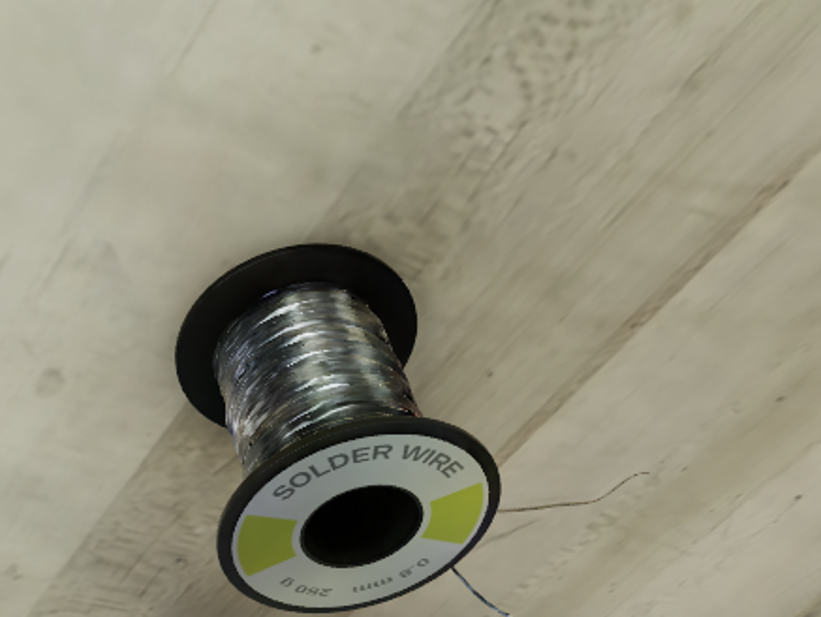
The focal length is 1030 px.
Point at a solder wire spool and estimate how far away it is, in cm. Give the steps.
Location: (380, 514)
Opposite edges: (244, 594), (490, 452)
Apparent size = sqrt((490 - 244)^2 + (594 - 452)^2) = 284 px
Real size: about 5.5 cm
Distance from the camera = focal length * real size / apparent size = 1030 * 5.5 / 284 = 19.9 cm
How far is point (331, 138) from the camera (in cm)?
19.8
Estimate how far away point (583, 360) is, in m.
0.26
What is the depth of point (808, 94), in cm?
21.5
